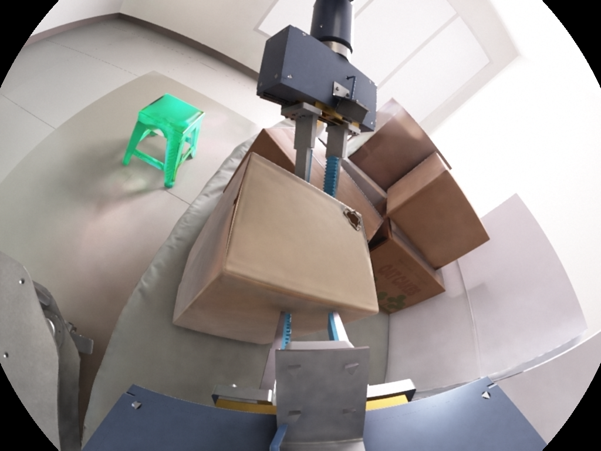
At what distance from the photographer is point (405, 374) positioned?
391mm

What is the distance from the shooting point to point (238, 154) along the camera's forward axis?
0.520m

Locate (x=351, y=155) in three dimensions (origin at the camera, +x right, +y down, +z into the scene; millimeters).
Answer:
(108, -148, 461)

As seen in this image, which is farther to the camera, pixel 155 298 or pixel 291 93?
pixel 155 298

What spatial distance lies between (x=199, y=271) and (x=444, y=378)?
18.69 inches

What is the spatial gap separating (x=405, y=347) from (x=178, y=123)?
41.25 inches

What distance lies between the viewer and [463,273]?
0.427 metres

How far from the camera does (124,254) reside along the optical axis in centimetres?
64.8

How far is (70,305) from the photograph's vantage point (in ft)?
1.417

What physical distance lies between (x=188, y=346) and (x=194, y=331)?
0.077 ft

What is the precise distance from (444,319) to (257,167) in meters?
0.493

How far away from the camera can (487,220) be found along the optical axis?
43.2cm

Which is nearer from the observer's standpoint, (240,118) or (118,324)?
(118,324)

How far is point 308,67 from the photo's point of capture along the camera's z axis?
18.6cm

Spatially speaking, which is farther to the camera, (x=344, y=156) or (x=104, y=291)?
(x=104, y=291)

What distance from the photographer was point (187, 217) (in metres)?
0.353

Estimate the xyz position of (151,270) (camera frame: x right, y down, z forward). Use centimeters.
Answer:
(-21.2, 6.4, 27.2)
